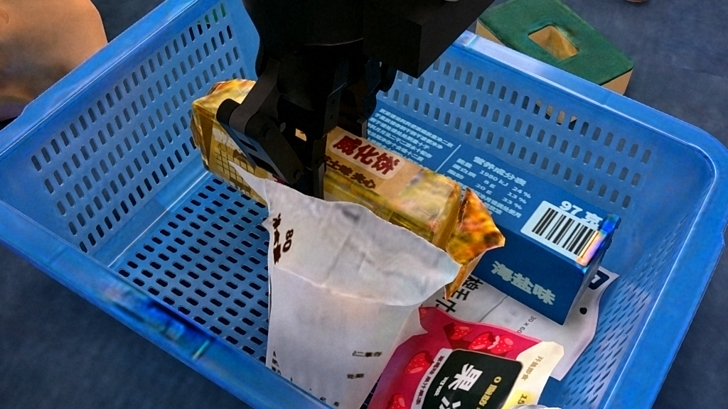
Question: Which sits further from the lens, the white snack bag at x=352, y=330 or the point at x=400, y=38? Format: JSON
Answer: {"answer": "white snack bag at x=352, y=330"}

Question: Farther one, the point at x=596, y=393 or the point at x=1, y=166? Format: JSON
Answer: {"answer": "point at x=1, y=166"}

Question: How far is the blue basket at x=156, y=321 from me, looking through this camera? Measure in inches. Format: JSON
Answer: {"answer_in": 15.1}

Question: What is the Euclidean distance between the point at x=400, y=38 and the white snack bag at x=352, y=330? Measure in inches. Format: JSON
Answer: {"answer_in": 5.8}

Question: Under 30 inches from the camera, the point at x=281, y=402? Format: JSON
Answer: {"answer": true}

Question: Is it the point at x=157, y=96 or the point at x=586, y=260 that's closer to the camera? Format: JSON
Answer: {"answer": "point at x=586, y=260"}

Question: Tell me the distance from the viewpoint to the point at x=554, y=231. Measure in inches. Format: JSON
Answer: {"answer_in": 18.1}

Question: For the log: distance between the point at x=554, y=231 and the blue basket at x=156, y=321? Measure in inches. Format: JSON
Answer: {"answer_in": 8.5}

